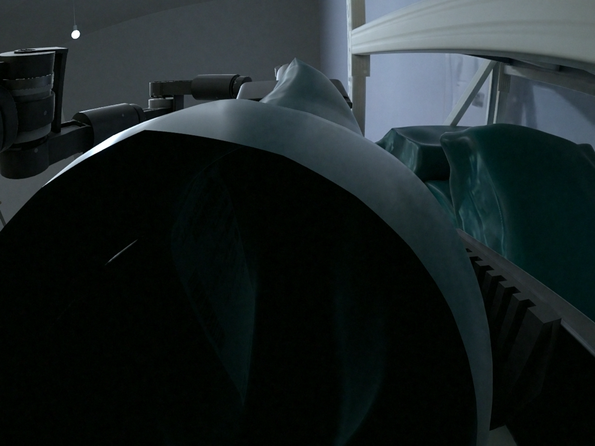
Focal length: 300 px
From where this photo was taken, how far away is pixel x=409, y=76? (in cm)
about 118.6 cm

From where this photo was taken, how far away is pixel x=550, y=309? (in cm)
about 3.0 cm

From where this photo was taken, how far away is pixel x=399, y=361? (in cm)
about 6.8 cm

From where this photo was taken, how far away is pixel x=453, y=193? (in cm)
about 32.8 cm

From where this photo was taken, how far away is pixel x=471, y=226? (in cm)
about 28.8 cm

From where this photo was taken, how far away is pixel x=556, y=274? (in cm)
about 18.7 cm

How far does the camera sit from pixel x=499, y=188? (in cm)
about 23.7 cm

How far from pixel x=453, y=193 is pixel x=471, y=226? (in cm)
about 5.5 cm

